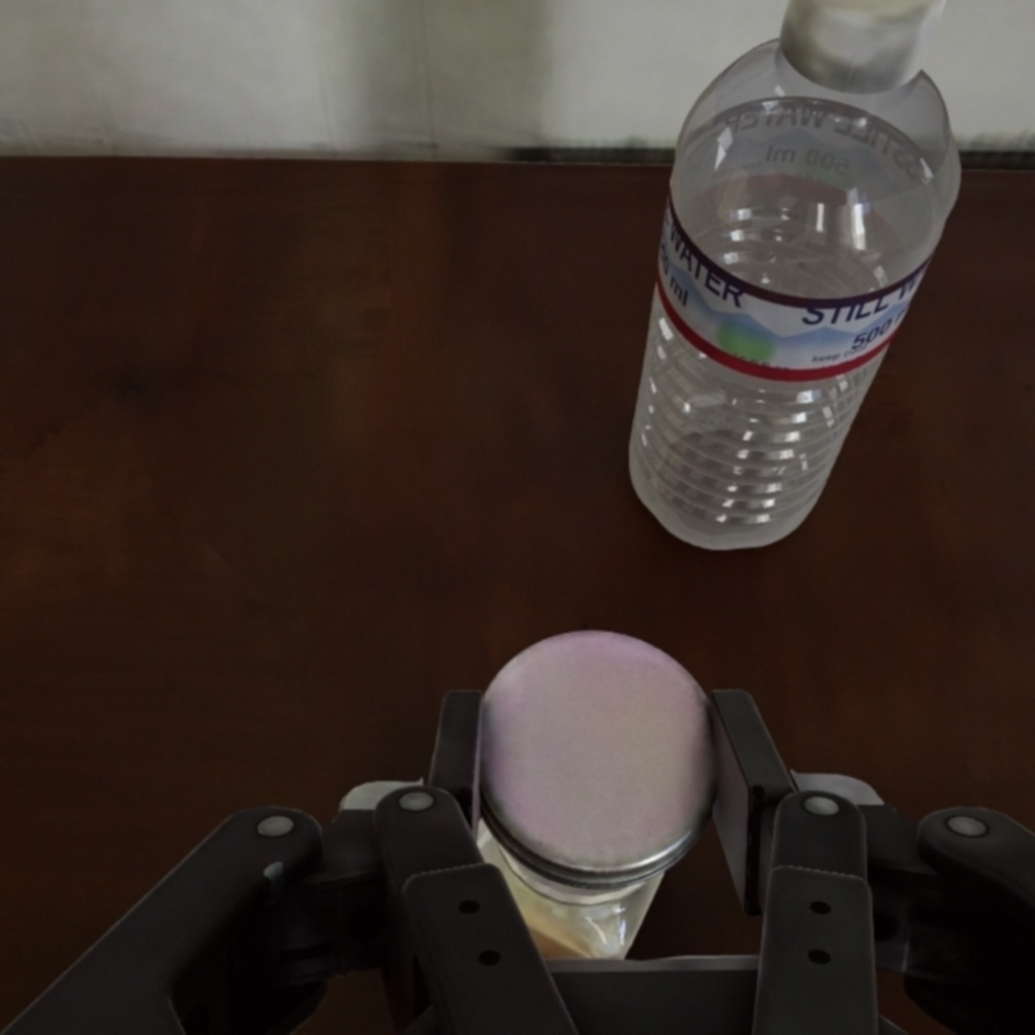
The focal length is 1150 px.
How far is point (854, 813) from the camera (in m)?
0.16
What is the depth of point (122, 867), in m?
0.33
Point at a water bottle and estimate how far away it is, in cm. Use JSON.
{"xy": [784, 201], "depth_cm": 24.4}
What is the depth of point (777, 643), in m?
0.37
